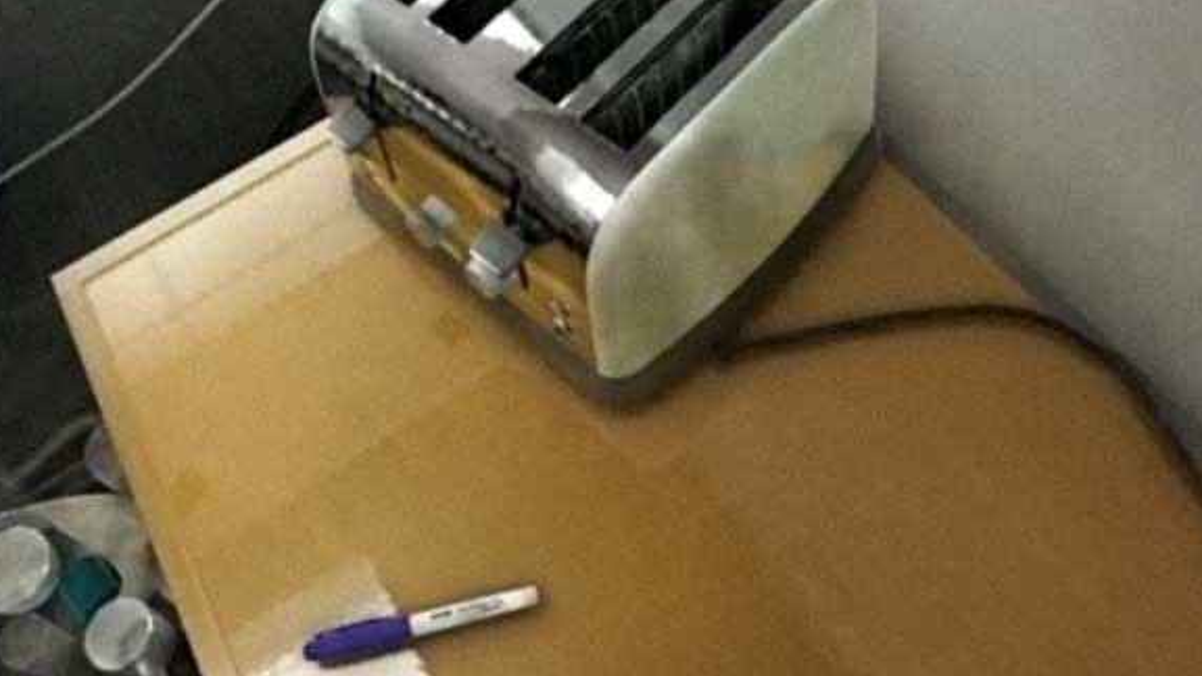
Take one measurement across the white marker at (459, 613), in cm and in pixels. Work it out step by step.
Real size ≈ 7.3 cm
Edges: (411, 626), (537, 594)
Apparent size = sqrt((537 - 411)^2 + (626 - 594)^2) = 130 px
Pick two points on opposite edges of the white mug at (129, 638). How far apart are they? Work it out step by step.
Real size ≈ 11.8 cm
Edges: (89, 622), (172, 655)
Apparent size = sqrt((172 - 89)^2 + (655 - 622)^2) = 89 px
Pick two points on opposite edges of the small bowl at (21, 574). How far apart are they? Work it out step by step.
Real size ≈ 11.8 cm
Edges: (14, 527), (14, 613)
Apparent size = 613 - 527 = 86 px
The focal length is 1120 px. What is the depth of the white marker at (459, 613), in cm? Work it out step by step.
Distance = focal length * real size / apparent size = 1120 * 7.3 / 130 = 62.9 cm
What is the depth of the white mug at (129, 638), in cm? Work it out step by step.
Distance = focal length * real size / apparent size = 1120 * 11.8 / 89 = 148.5 cm
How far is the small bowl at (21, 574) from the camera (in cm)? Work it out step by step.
Distance = focal length * real size / apparent size = 1120 * 11.8 / 86 = 153.7 cm
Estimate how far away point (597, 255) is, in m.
0.574
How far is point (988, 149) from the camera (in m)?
0.712
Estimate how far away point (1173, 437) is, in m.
0.610
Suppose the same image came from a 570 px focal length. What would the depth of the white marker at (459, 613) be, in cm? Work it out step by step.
Distance = focal length * real size / apparent size = 570 * 7.3 / 130 = 32.0 cm
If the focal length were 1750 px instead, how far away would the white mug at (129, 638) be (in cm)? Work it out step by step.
Distance = focal length * real size / apparent size = 1750 * 11.8 / 89 = 232.0 cm
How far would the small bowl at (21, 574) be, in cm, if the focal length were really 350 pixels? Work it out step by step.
Distance = focal length * real size / apparent size = 350 * 11.8 / 86 = 48.0 cm
